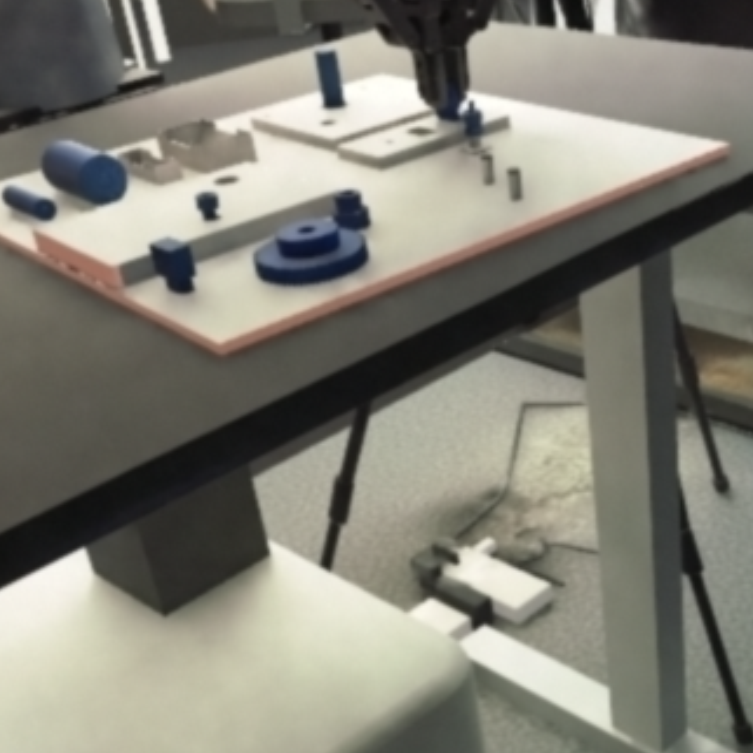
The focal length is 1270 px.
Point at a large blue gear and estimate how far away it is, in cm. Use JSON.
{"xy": [322, 247], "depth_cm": 68.4}
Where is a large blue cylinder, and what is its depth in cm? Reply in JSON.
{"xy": [85, 172], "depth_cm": 80.7}
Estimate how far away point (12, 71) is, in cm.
106.3
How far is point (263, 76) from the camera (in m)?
1.134
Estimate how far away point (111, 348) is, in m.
0.644
